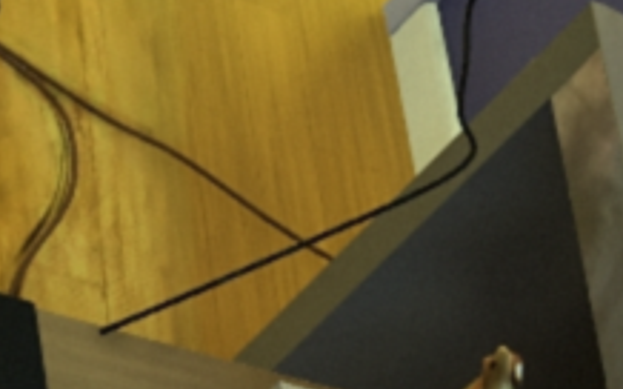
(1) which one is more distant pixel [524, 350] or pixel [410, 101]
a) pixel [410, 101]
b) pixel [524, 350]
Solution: a)
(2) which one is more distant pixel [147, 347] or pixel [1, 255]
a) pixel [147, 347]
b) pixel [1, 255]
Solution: b)
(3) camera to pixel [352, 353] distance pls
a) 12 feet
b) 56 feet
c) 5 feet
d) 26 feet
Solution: a)
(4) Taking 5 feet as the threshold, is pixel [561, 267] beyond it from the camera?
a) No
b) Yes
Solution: b)
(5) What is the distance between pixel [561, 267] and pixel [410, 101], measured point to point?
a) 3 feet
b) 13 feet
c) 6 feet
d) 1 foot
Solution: a)
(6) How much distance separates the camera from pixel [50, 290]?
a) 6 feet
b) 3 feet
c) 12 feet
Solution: c)
